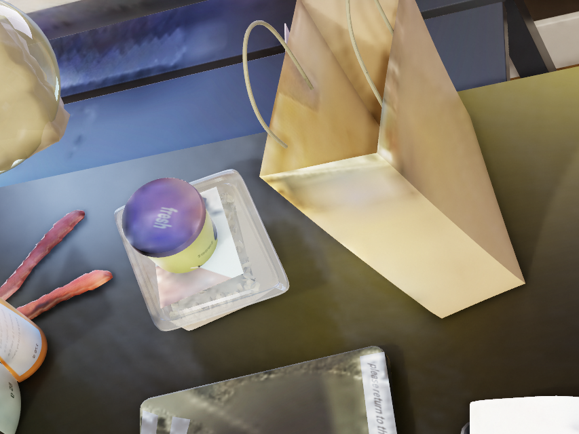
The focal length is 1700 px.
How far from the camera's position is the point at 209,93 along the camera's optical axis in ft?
8.129

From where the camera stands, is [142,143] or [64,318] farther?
[142,143]

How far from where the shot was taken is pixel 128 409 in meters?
1.879

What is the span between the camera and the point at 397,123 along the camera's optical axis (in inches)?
63.66

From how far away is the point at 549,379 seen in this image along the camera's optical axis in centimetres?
169.8

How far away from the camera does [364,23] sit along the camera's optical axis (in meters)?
1.751

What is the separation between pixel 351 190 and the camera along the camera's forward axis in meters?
1.625

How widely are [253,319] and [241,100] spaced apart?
2.099 ft

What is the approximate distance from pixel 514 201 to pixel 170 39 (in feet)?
2.927

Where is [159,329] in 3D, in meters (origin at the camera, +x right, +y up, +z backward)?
(-0.146, -0.127, -1.916)

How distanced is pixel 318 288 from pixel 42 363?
0.343 m

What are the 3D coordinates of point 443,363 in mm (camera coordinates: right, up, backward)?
(159, -151, -1754)

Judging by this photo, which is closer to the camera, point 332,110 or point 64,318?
point 332,110

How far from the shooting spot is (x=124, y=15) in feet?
8.968

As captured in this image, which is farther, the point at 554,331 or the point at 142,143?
the point at 142,143

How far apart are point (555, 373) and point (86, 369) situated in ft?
1.793

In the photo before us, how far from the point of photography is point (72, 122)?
8.395 ft

